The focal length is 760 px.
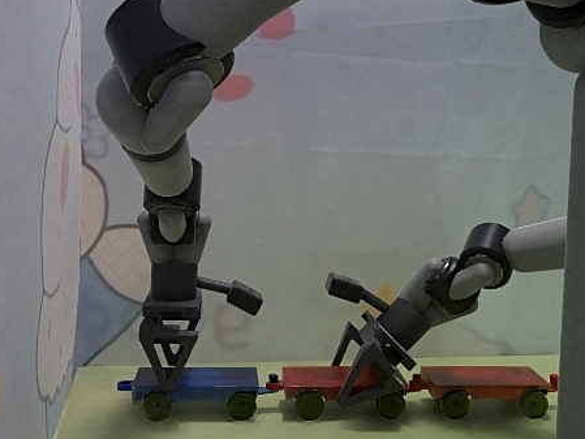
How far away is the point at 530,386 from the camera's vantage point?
0.96 meters

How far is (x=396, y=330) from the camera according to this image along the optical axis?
3.106 ft

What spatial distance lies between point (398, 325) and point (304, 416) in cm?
15.9

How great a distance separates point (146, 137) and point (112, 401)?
0.48m

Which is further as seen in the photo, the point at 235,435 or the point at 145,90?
the point at 235,435

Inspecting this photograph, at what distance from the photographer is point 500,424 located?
0.95 metres

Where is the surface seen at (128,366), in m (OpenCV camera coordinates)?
(-0.238, 0.212, 1.129)

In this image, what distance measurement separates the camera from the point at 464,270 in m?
0.91

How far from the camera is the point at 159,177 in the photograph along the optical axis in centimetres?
75.7

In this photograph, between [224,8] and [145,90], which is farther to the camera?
[145,90]

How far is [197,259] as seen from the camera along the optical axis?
93.4cm

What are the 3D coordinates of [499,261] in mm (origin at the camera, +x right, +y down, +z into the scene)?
(242, 48, 885)

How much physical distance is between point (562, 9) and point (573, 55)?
0.03m

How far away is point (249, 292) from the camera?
943mm

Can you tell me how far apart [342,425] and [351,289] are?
16.2cm

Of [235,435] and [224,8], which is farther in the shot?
[235,435]

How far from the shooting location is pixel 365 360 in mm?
909
